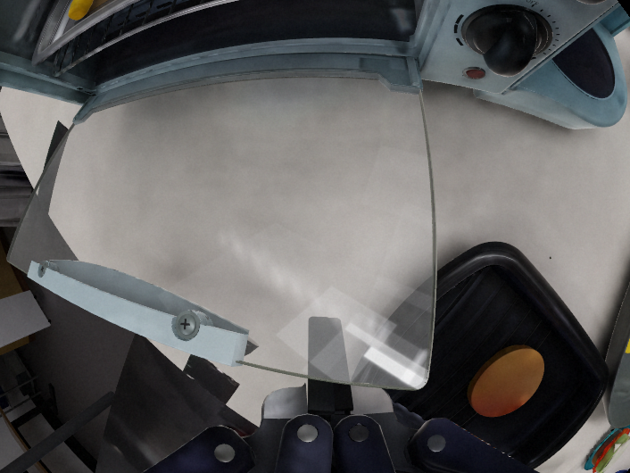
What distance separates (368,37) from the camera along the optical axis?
0.374 feet

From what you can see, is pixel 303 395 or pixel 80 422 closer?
pixel 303 395

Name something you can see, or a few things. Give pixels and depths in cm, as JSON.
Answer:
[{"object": "toy burger patty", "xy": [518, 363], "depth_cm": 14.8}]

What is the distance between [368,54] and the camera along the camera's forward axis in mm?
119

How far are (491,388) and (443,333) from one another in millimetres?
67

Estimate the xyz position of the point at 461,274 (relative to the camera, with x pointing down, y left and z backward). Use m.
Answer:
(0.020, -0.081, -0.133)

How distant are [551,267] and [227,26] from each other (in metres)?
0.277

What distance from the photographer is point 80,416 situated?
0.387 m

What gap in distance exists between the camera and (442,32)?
0.081 metres

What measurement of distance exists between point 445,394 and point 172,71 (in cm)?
30.0

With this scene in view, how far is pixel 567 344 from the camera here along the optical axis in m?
0.142

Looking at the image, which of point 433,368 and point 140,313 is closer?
point 140,313

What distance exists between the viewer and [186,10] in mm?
80

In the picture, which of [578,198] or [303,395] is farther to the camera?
[578,198]

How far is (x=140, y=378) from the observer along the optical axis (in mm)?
279

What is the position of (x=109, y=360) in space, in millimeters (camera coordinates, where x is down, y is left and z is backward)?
(761, 1271, -1216)

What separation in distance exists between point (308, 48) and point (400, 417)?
0.819 ft

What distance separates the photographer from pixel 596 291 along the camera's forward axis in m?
0.140
